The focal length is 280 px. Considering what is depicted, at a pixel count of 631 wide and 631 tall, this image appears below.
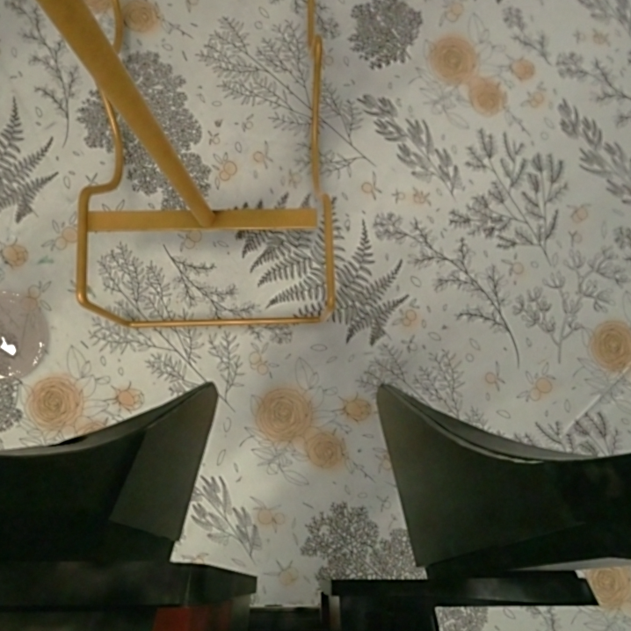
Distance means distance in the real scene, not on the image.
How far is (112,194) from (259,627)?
0.283 meters

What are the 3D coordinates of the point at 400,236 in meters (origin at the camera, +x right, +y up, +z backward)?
(0.065, 0.056, -0.241)

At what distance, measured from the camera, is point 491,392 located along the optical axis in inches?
8.66

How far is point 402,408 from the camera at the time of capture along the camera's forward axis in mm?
112

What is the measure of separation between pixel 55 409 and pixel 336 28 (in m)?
0.372

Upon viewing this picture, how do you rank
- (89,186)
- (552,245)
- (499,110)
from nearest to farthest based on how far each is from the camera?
(89,186) → (552,245) → (499,110)

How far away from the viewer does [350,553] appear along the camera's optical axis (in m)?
0.187

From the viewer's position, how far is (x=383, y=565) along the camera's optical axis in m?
0.187

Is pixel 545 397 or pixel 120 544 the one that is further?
pixel 545 397

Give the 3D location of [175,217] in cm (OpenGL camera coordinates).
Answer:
(-8.6, 5.5, -18.2)

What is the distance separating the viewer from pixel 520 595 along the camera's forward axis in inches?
2.19

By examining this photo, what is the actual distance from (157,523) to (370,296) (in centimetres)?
19.3

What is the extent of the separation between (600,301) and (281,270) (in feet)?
0.833

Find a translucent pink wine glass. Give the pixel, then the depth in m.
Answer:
[15, 326], 0.199 m

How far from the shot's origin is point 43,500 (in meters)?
0.046

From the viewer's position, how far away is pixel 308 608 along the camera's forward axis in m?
0.073

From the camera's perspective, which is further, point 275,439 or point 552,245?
point 552,245

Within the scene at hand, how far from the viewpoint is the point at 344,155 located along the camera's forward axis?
0.252 metres
